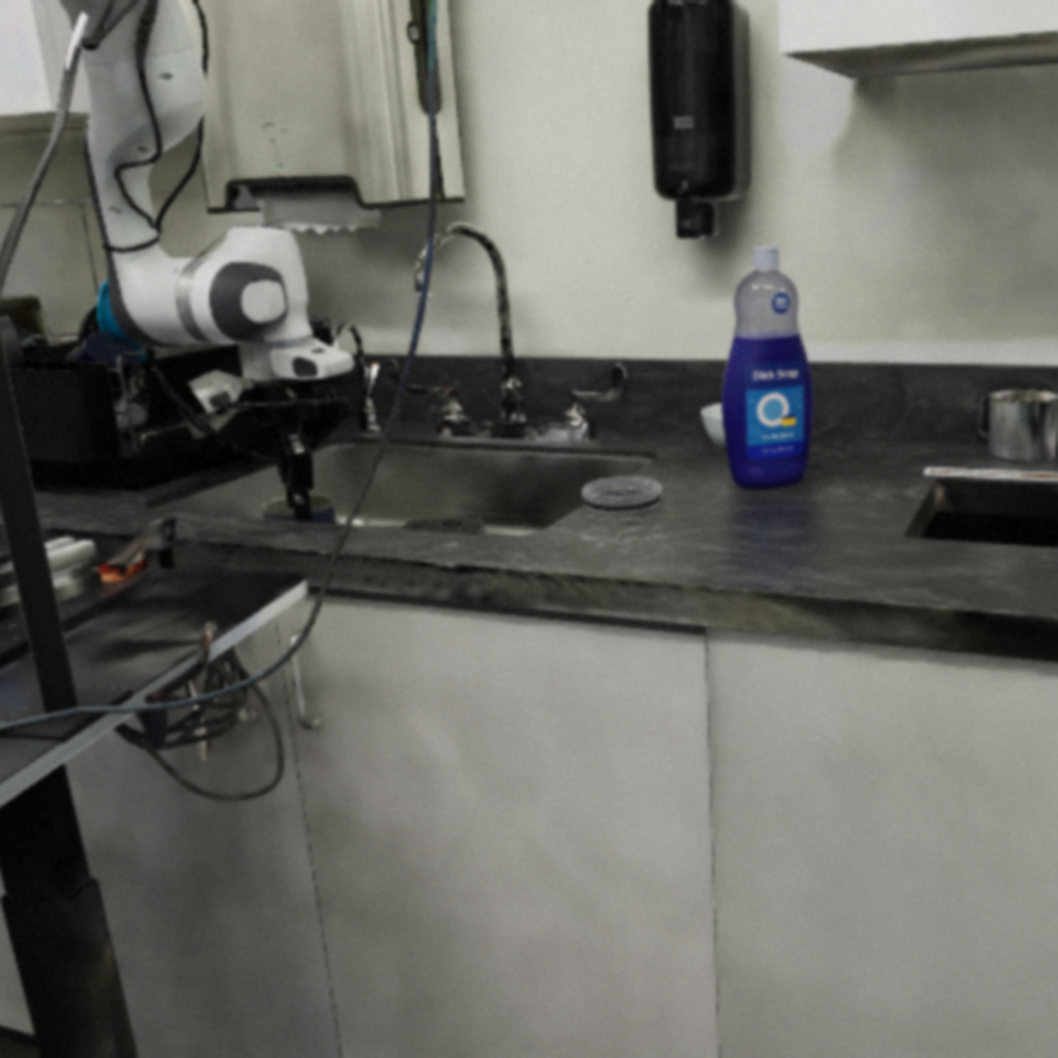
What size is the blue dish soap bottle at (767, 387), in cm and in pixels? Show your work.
Actual span: about 24.4 cm
Edges: (767, 268), (767, 488)
Span in the image = 488 - 268 = 220 px
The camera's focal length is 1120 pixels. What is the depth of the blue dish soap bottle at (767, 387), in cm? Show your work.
Distance from the camera = focal length * actual span / span in the image = 1120 * 24.4 / 220 = 124.2 cm
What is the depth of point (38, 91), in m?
1.435
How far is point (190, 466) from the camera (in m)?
1.451
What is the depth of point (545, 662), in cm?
107.8
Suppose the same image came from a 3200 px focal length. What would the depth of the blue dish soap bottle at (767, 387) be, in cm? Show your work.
Distance from the camera = focal length * actual span / span in the image = 3200 * 24.4 / 220 = 354.9 cm
